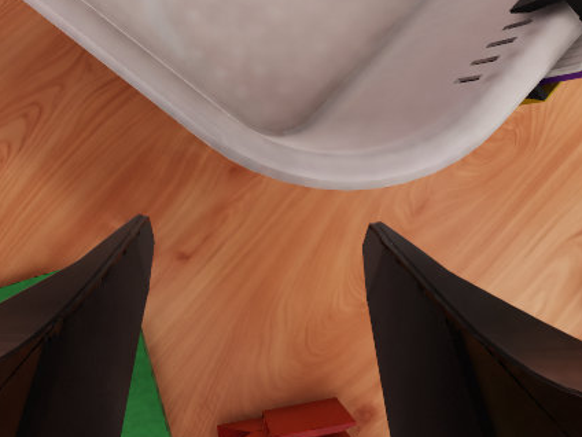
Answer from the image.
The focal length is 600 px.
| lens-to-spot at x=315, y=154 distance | 20.3 cm |
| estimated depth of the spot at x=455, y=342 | 9.1 cm |
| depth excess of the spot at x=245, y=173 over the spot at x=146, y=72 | 17.5 cm |
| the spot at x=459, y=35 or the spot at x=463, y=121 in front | the spot at x=463, y=121 |
